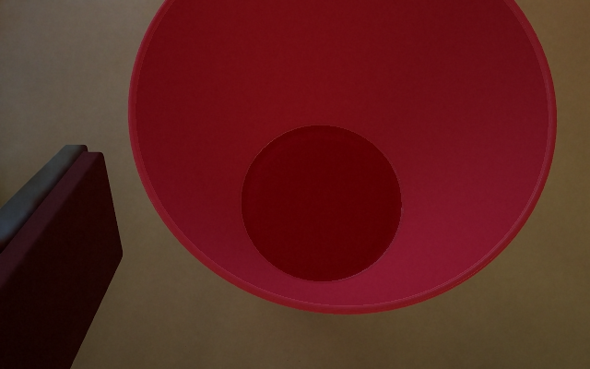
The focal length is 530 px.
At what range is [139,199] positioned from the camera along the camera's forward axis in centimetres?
17.3

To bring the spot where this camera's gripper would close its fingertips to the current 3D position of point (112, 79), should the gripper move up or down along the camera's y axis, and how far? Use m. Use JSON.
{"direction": "up", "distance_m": 0.040}

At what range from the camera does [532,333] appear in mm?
161

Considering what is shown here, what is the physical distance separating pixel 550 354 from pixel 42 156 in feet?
0.573

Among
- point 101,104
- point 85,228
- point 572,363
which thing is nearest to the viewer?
point 85,228

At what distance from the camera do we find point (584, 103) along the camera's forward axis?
18.1 cm

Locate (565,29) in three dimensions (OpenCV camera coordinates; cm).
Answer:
(9.7, -5.6, 18.9)

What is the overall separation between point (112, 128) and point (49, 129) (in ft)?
0.071

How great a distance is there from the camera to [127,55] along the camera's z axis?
187 mm

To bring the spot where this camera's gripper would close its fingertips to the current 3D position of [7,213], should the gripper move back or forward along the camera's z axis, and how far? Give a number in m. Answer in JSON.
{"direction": "back", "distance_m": 0.023}

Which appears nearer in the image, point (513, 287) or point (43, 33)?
point (513, 287)

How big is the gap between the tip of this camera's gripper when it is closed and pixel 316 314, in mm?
81

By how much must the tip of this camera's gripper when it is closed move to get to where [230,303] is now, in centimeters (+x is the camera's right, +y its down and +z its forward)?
(-3.1, 3.4, 7.3)

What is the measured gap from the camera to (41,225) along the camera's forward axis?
6.6cm

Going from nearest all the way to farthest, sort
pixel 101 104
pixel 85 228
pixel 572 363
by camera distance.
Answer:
pixel 85 228 → pixel 572 363 → pixel 101 104

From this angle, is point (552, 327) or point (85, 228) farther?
point (552, 327)

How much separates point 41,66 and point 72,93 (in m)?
0.016

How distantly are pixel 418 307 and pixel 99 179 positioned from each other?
11.3 centimetres

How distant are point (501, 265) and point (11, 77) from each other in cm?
17.8

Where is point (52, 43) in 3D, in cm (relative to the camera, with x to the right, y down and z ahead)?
(-8.7, -5.0, 18.8)

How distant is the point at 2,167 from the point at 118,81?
4.8cm

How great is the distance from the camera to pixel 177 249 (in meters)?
0.169

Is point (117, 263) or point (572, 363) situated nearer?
point (117, 263)

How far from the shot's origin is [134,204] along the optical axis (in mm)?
173

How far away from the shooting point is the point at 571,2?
192 millimetres

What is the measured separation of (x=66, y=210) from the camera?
0.072 meters

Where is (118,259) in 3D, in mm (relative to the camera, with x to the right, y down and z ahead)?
(-31, 13, 93)
